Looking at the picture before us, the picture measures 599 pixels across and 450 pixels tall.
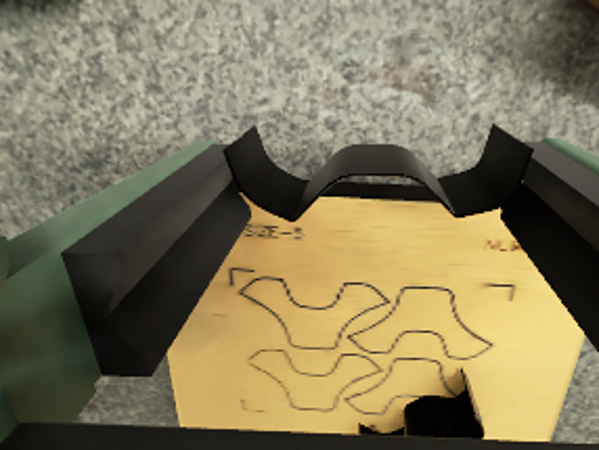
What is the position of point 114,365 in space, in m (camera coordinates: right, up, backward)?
(-0.026, -0.019, -0.061)

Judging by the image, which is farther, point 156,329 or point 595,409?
point 595,409

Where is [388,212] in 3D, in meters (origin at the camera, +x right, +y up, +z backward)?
(0.039, 0.007, -0.146)

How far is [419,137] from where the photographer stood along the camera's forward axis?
0.146m

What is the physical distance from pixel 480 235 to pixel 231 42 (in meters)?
0.131

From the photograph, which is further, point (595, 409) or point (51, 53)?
point (595, 409)

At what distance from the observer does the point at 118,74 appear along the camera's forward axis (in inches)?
6.08

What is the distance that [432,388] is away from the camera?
0.192 meters

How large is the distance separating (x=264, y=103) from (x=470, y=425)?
175 mm

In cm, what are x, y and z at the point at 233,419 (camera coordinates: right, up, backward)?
(-3.2, -10.1, -22.4)

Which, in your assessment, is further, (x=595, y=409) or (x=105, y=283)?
(x=595, y=409)

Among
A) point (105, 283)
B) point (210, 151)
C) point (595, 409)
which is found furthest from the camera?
point (595, 409)

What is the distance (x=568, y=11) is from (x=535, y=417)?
197 mm

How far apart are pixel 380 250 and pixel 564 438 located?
18.4cm

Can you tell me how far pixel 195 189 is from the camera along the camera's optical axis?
0.069 meters

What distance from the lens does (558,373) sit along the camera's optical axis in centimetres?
17.5

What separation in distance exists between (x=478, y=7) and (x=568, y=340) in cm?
15.6

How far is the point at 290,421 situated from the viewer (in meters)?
0.219

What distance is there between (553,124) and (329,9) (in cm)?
10.5

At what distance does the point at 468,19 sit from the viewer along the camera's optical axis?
11.9 centimetres

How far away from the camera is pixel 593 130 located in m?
0.131

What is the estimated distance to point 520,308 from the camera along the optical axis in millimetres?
160

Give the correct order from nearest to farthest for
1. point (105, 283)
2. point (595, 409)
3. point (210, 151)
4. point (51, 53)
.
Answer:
point (105, 283)
point (210, 151)
point (51, 53)
point (595, 409)
